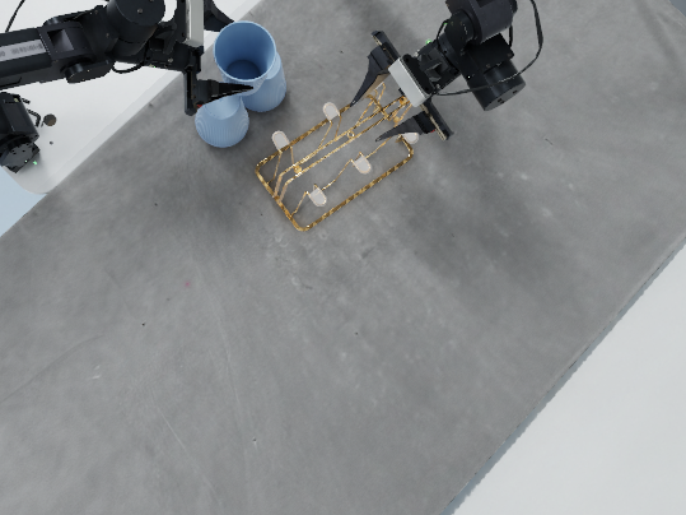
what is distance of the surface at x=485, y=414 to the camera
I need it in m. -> 1.31
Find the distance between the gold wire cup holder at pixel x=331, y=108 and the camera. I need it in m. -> 1.19
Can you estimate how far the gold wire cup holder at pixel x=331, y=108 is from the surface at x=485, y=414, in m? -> 0.53
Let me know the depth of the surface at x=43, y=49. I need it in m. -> 0.96
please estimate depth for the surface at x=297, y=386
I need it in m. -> 1.28
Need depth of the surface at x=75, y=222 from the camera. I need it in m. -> 1.27
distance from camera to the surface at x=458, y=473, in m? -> 1.29
